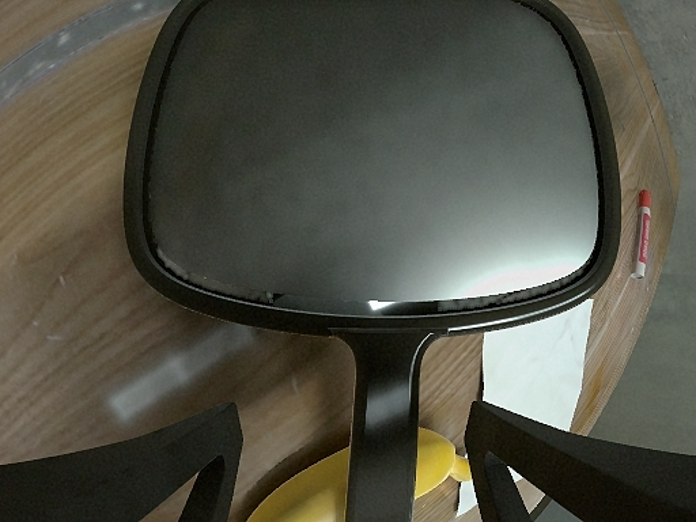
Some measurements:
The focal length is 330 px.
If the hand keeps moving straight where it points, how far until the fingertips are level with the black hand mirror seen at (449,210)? 32 millimetres.
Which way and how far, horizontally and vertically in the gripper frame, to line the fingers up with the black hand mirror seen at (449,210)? Right by 30 millimetres, up by 53 millimetres.
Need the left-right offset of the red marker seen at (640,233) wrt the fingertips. Right by 351 millimetres.
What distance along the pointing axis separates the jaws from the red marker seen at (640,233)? 221 millimetres.
